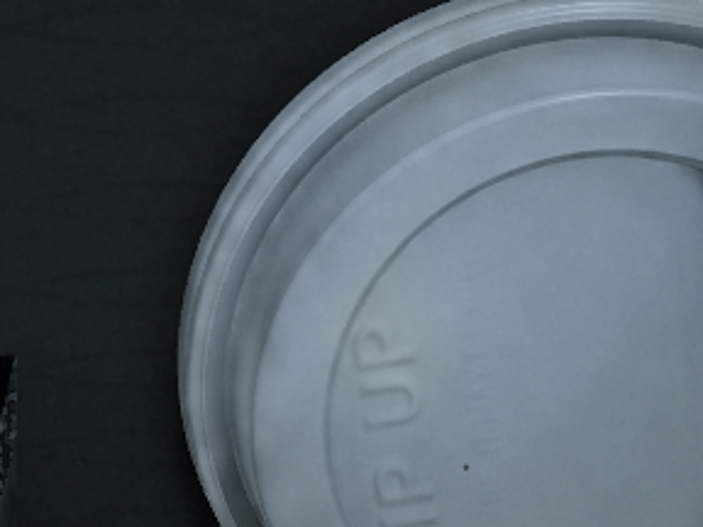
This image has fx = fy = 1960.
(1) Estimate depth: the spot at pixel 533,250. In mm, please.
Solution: 211mm
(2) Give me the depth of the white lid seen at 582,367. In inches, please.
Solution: 8.5in
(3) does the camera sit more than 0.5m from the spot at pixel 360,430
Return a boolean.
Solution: false
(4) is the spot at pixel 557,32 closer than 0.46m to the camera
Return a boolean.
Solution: true
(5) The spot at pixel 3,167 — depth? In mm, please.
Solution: 219mm
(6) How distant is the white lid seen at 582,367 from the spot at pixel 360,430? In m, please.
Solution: 0.025m
